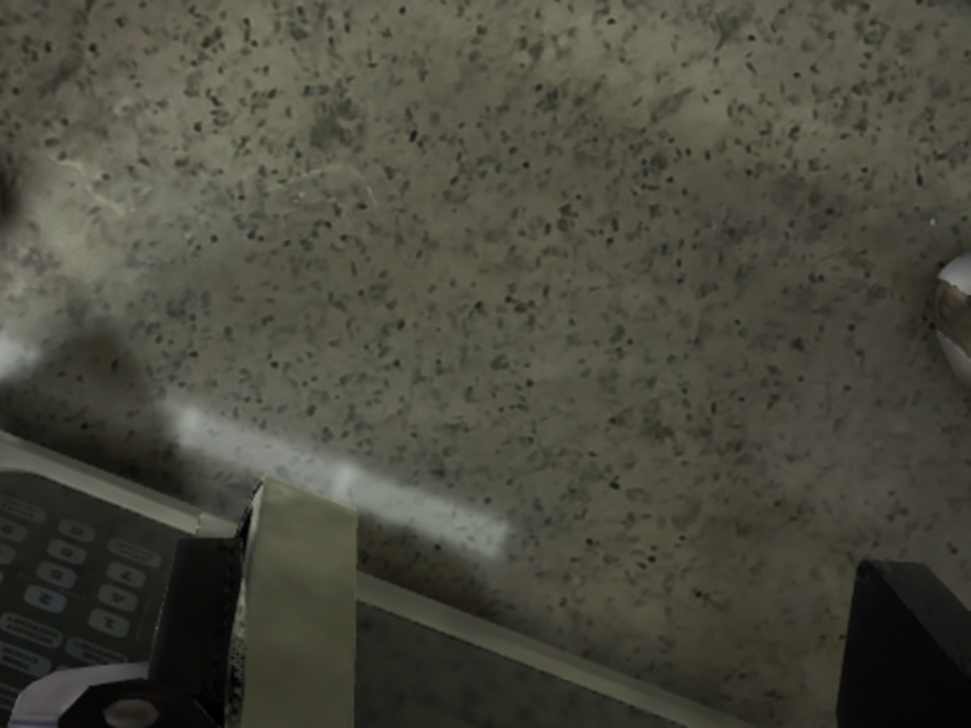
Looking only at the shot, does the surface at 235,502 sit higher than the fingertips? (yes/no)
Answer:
Yes
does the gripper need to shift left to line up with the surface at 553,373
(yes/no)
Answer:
No
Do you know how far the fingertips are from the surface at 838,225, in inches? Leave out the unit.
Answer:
13.8
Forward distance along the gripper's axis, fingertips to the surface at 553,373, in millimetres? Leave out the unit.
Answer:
324
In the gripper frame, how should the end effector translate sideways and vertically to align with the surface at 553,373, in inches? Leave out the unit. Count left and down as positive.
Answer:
[-2.2, +2.6]
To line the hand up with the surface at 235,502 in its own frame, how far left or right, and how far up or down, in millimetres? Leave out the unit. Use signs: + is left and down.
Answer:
[+55, +118]
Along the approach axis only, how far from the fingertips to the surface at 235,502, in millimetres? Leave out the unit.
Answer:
331
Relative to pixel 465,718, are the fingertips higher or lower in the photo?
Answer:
Higher
